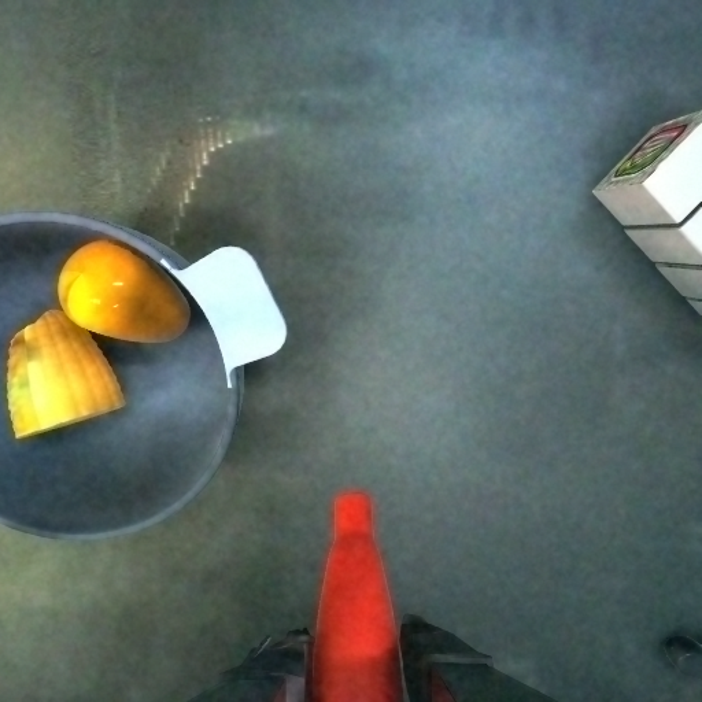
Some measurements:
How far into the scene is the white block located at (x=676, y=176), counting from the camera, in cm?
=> about 17.4 centimeters
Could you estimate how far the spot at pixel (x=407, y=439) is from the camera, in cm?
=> about 23.4 centimeters
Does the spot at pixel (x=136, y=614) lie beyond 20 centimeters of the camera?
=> yes
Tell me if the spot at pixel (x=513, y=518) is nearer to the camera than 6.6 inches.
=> no
